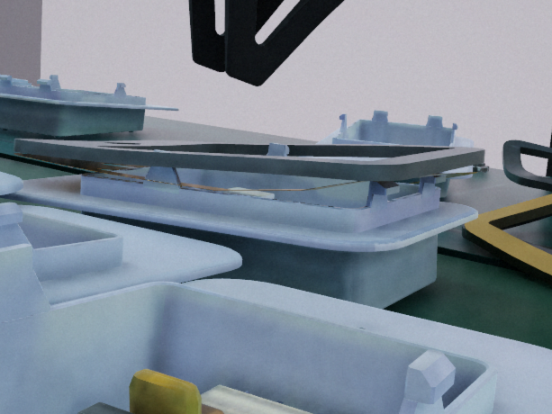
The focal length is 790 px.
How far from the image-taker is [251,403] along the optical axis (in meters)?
0.15

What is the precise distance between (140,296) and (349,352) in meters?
0.04

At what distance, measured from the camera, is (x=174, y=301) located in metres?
0.17

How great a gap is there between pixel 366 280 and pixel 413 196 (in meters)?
0.04

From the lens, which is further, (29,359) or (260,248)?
(260,248)

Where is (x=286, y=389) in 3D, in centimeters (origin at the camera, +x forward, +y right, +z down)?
(15.7, 0.2, 3.6)

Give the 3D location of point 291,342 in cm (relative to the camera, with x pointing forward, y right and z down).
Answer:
(15.6, 0.3, 2.7)

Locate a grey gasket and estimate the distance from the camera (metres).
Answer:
[411,156], 0.263 metres

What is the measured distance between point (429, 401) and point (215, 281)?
11.7 cm

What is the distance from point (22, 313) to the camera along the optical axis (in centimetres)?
13.8

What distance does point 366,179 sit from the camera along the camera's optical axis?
0.765 feet

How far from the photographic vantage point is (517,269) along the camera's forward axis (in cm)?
34.1

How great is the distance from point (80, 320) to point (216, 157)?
117mm

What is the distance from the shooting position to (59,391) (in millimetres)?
149

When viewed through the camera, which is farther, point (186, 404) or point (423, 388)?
point (186, 404)

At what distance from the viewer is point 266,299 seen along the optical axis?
0.635ft

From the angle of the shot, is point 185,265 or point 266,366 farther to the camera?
point 185,265

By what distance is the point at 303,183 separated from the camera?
13.12 inches
